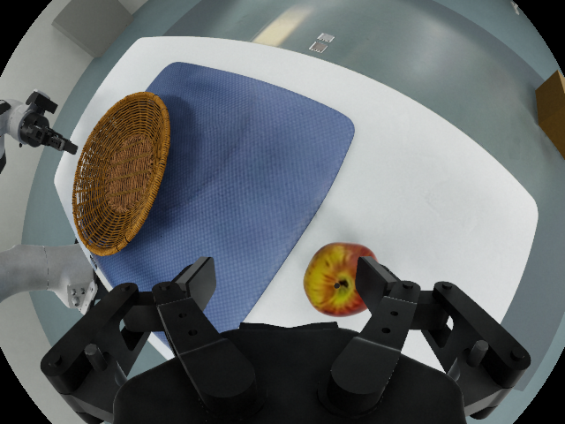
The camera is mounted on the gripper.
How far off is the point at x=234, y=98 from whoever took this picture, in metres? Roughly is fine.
Roughly 0.29m from the viewpoint.
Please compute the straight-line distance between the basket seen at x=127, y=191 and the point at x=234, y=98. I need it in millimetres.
It's about 237mm.
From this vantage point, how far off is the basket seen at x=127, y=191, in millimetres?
304mm, roughly.
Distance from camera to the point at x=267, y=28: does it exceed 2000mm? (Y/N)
N.
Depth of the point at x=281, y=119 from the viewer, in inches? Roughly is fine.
Depth: 11in.
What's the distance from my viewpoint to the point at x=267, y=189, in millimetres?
Its depth is about 260mm.
